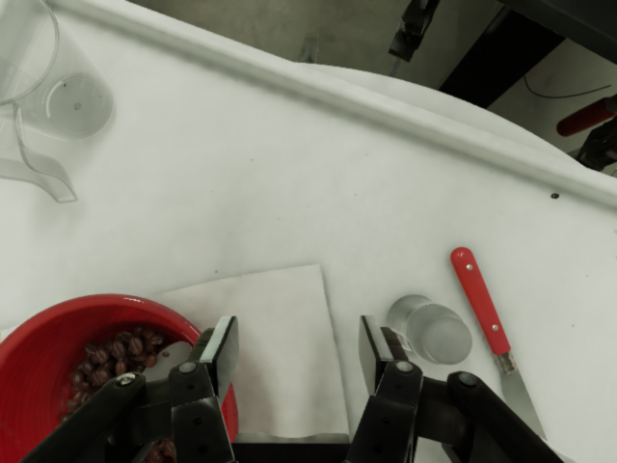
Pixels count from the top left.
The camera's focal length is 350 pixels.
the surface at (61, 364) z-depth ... 25.3cm
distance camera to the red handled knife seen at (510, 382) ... 27.3cm
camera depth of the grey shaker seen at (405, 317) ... 24.8cm
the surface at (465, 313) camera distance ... 28.2cm
